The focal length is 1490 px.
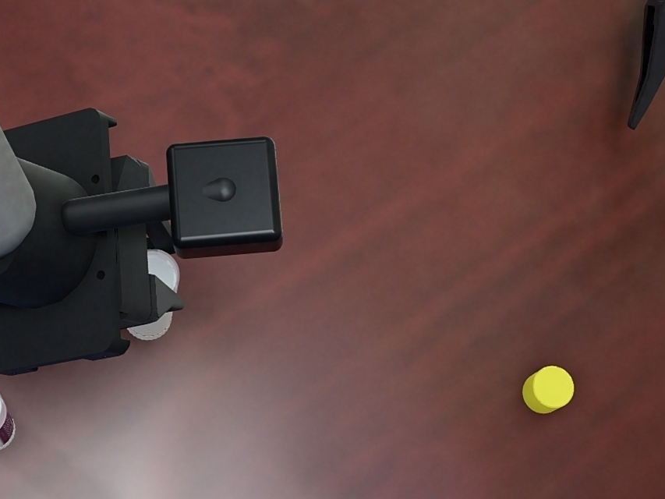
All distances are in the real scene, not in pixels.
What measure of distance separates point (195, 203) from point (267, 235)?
0.030 metres

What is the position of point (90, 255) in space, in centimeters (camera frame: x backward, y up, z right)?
(-59.3, -0.2, -9.7)

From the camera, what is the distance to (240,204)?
0.561 meters

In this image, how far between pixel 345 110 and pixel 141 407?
227 mm

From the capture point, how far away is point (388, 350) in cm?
90.6

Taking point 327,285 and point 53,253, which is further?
point 327,285

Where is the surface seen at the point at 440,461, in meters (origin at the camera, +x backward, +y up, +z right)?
(-0.893, -0.128, 0.065)

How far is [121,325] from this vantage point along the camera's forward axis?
24.04 inches

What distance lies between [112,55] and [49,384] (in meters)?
0.210

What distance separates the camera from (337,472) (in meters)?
0.883

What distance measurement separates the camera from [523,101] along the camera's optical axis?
3.144 ft

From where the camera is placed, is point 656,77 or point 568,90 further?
point 568,90

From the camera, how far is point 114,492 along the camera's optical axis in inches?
33.96

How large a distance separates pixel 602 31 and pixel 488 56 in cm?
8.0

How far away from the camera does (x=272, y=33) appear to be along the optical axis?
3.105ft

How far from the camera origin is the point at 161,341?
2.914ft
